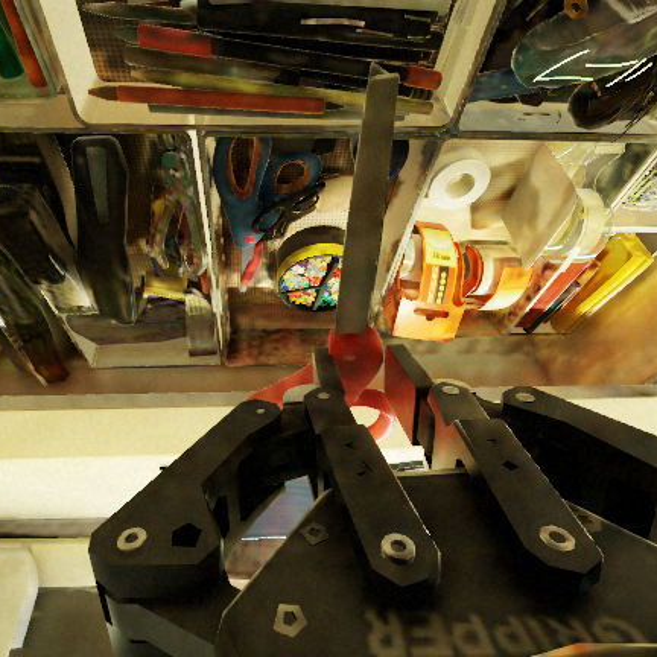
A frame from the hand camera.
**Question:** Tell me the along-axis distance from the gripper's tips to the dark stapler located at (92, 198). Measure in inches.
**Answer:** 7.1

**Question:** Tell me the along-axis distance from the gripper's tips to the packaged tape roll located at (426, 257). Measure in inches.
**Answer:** 8.3

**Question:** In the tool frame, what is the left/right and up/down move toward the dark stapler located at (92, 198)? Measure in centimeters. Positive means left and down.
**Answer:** [+16.5, -5.5]

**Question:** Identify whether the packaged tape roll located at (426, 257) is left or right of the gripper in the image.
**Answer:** right

